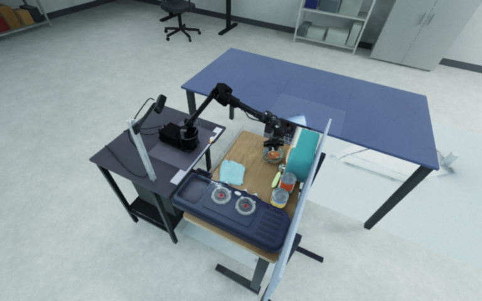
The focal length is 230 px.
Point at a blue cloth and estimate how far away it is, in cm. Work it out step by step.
Location: (226, 174)
Edge pixels: (219, 170), (244, 174)
Size in the image = sqrt((244 - 219)^2 + (174 - 170)^2) = 25 px
Physical size ≈ 11.6 cm
Distance from the camera = focal length * physical size / size in the image = 230 * 11.6 / 25 = 106.7 cm
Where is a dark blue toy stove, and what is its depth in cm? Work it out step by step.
Location: (208, 204)
Edge pixels: (182, 183), (286, 235)
Size in the image = sqrt((286 - 182)^2 + (235 - 183)^2) = 116 px
Physical size ≈ 47.8 cm
Distance from the camera = focal length * physical size / size in the image = 230 * 47.8 / 116 = 94.8 cm
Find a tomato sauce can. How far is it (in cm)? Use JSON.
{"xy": [286, 180], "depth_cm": 95.9}
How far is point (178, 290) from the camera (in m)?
1.32
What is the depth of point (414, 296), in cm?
135.0
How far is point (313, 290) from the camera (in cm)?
135.1
